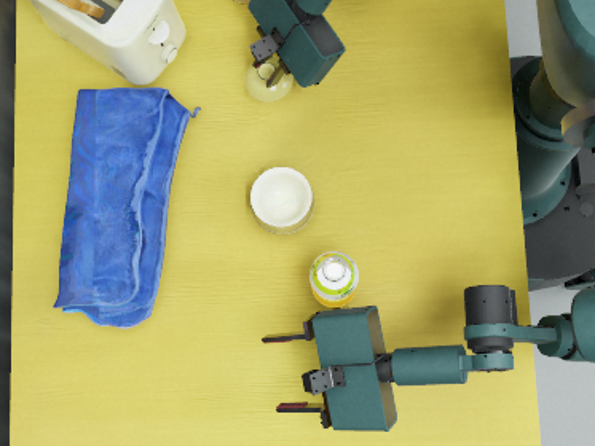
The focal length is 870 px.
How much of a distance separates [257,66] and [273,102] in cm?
7.5

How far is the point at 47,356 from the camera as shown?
1310 mm

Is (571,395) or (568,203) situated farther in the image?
(571,395)

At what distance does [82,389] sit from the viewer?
1.299m

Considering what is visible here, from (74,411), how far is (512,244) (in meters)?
0.702

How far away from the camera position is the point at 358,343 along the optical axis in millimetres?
1077

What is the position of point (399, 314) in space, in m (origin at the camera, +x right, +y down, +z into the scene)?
(0.150, 0.136, 1.303)

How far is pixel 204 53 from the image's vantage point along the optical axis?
4.574ft

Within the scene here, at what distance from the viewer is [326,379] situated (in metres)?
1.091

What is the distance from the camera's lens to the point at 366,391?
1.084 meters

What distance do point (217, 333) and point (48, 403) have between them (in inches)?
10.92

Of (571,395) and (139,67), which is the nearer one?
(139,67)

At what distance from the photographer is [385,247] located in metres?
1.323

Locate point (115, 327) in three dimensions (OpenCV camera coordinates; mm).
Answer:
(-277, 159, 1315)

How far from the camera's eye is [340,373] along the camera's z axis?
1091 mm

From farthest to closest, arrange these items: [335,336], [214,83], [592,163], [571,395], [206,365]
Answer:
[571,395] > [592,163] > [214,83] > [206,365] > [335,336]

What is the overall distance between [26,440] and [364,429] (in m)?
0.532
